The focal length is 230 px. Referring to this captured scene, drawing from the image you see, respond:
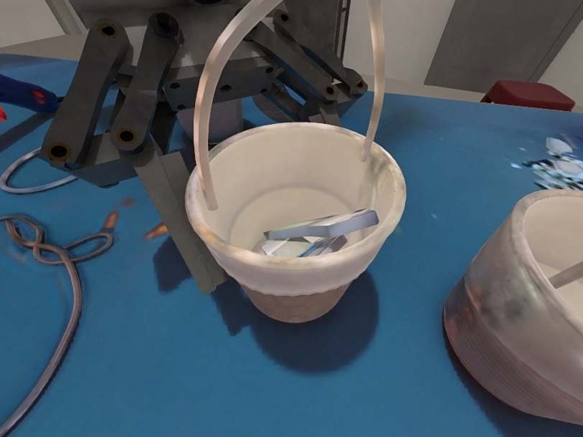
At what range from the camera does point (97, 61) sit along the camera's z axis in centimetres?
8.3

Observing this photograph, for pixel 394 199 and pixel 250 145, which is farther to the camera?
pixel 250 145

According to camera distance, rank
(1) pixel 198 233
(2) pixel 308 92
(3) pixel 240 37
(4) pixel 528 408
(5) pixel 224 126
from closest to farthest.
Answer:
(3) pixel 240 37 < (1) pixel 198 233 < (4) pixel 528 408 < (2) pixel 308 92 < (5) pixel 224 126

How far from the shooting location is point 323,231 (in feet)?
0.28

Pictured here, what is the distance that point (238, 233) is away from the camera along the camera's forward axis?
11.1cm

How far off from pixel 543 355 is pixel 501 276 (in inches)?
0.85

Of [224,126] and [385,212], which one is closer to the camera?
[385,212]

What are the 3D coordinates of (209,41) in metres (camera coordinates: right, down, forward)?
(-0.036, -0.079, 0.100)

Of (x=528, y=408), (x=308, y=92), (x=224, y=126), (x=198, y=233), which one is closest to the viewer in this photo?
(x=198, y=233)

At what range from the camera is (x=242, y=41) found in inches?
4.09

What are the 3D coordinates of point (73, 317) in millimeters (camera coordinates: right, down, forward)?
(-106, 48, 124)

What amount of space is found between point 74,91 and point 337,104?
4.18 inches

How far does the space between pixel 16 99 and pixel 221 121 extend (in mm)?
205

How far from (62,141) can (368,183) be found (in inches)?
4.24

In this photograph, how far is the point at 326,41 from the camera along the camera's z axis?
1.526ft

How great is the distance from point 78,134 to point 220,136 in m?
0.15

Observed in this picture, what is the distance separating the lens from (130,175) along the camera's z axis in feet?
0.34

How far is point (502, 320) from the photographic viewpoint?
2.82 inches

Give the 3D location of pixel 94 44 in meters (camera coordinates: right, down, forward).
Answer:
(-0.070, -0.063, 0.083)

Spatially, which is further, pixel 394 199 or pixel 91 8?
pixel 91 8

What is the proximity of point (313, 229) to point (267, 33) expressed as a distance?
0.09 metres

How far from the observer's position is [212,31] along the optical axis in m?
0.10

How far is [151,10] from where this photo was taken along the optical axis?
9.4cm
